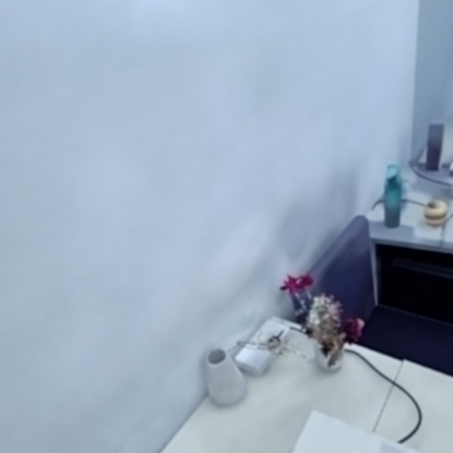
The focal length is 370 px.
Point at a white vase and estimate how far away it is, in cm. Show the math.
Position in the image: (233, 392)
Edges: (209, 352), (235, 404)
Apparent size = √((235 - 209)² + (404 - 352)²) = 58 px
True size ≈ 13.8 cm
Depth = focal length · true size / apparent size = 370 · 13.8 / 58 = 88.0 cm
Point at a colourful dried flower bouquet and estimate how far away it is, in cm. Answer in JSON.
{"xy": [349, 331], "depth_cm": 69.7}
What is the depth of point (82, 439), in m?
0.64
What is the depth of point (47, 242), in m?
0.53
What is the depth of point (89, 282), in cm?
59.3
